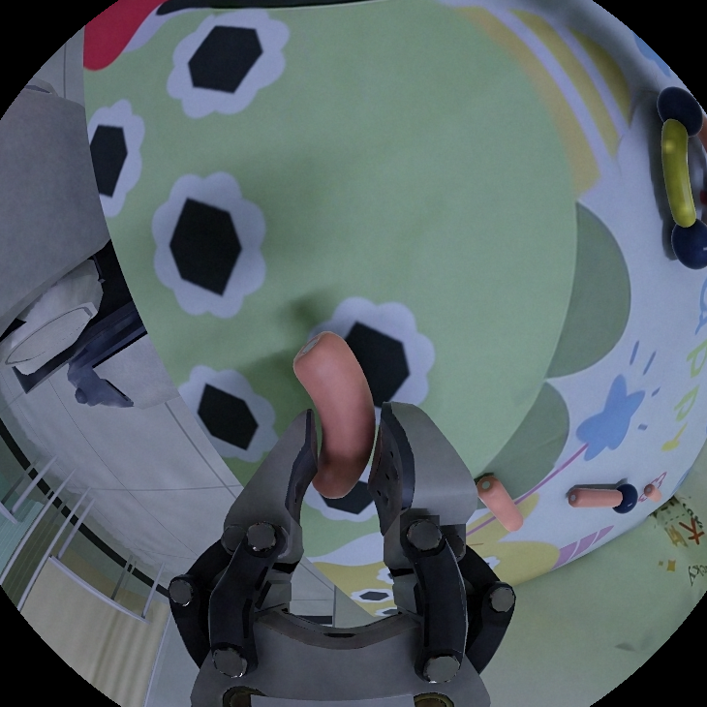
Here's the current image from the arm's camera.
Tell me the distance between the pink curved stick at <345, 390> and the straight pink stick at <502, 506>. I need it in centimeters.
17.3 centimeters
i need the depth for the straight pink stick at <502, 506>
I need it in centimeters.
17.3 centimeters
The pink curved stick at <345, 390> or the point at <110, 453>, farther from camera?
the point at <110, 453>
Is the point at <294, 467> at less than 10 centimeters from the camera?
yes
